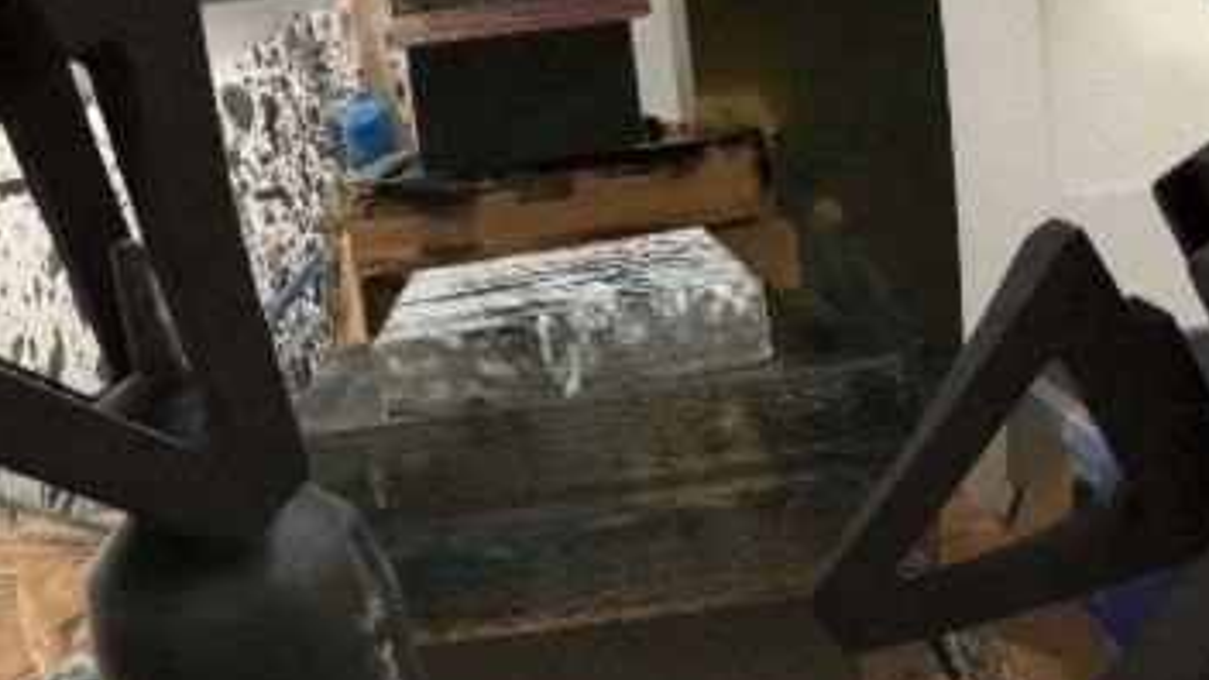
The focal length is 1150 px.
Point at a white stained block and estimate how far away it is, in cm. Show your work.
Position in the image: (468, 352)
Edges: (374, 351), (762, 290)
Size in the image = √((762 - 374)² + (351 - 290)²) = 393 px
Real size ≈ 9.1 cm
Distance from the camera = focal length · real size / size in the image = 1150 · 9.1 / 393 = 26.6 cm
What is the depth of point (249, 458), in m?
0.134
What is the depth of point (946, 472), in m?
0.183
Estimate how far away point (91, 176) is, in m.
0.156
